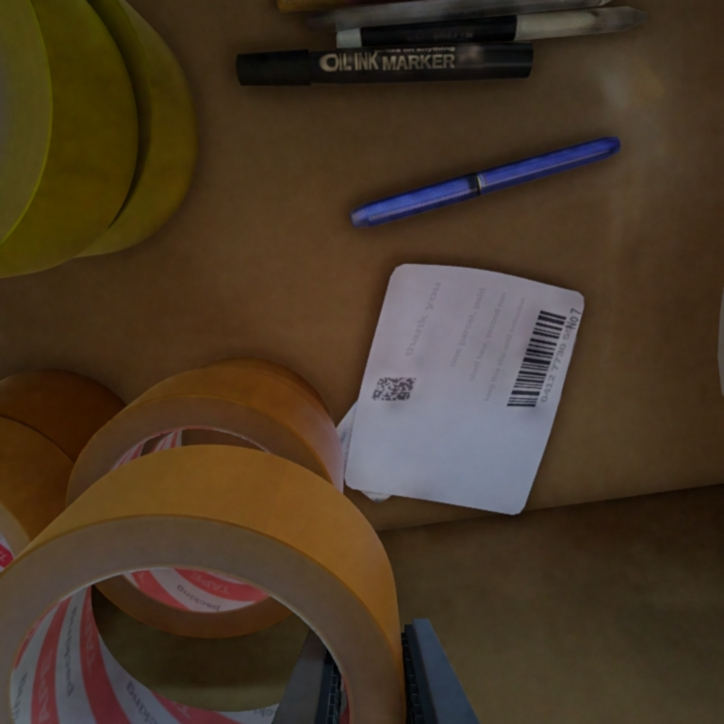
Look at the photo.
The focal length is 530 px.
The camera's distance to the blue pen located at 415,197 comes out to 26 cm.
The camera is separated from the yellow tape roll located at 162,133 by 21 cm.
Seen from the camera, the spot at pixel 485,308 lies at a depth of 27 cm.
The black marker located at 392,59 is at a depth of 24 cm.
The spot at pixel 107,465 has a depth from the camera of 19 cm.
Measured in 3D, the distance from the spot at pixel 153,682 to the blue pen located at 415,197 is 25 cm.
From the viewpoint of this photo, the spot at pixel 699,569 is 25 cm away.
With the spot at pixel 591,106 set to zero depth, the spot at pixel 480,526 sits at 4 cm.
